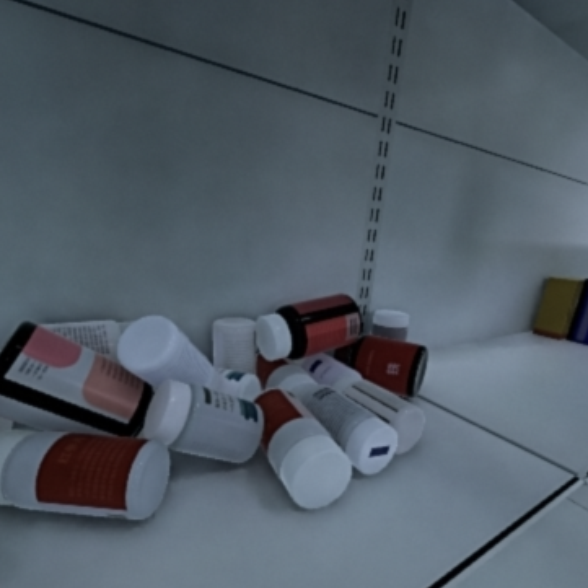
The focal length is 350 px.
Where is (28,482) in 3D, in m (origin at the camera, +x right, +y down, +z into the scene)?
(-0.154, 0.114, 0.189)

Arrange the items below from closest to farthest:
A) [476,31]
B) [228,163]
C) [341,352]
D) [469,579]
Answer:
[228,163] < [341,352] < [476,31] < [469,579]

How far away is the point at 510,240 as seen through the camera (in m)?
0.655

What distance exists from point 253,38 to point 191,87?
75 millimetres

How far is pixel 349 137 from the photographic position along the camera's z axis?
17.12 inches

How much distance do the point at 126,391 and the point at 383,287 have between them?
0.371 m

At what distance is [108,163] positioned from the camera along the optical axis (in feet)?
1.036

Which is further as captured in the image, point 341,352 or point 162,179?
point 341,352

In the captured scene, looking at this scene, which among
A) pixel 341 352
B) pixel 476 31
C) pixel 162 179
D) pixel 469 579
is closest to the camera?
pixel 162 179

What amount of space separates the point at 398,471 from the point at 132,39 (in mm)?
398

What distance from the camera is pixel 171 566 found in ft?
0.554

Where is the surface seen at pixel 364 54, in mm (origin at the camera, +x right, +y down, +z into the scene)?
(78, -241, 428)

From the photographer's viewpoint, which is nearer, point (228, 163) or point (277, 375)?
point (277, 375)

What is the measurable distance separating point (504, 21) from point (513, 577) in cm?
107.3

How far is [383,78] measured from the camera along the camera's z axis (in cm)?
44.6

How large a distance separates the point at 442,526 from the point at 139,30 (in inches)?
16.85

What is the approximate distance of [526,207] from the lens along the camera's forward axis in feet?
2.167

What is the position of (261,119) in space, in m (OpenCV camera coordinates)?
(-0.029, -0.156, 0.378)

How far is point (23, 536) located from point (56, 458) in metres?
0.050

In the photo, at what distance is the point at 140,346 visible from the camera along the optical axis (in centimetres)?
24.8

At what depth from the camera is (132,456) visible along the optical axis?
0.196m

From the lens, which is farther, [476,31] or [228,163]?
[476,31]

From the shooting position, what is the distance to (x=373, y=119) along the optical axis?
44.9 centimetres
